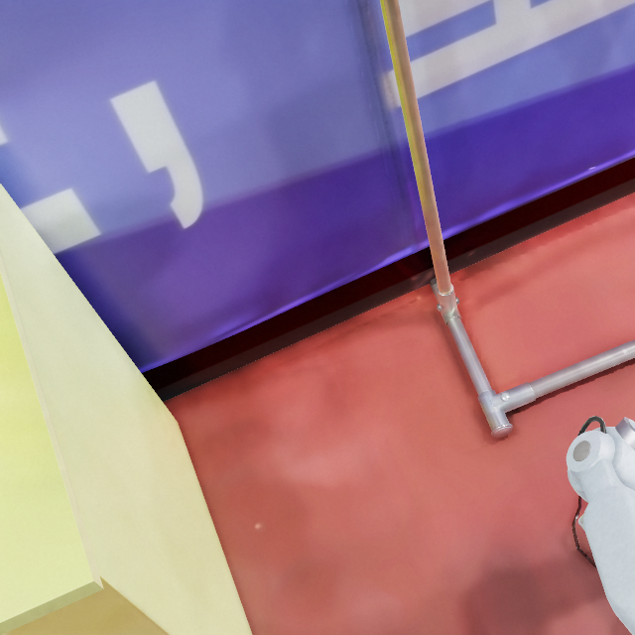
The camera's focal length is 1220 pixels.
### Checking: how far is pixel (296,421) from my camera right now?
6ft

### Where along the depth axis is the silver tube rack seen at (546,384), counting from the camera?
6ft

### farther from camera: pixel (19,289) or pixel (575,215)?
pixel (575,215)

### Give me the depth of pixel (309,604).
6ft

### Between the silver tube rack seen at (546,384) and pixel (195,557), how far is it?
2ft

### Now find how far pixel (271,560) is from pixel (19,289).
2ft

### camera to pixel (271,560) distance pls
6ft

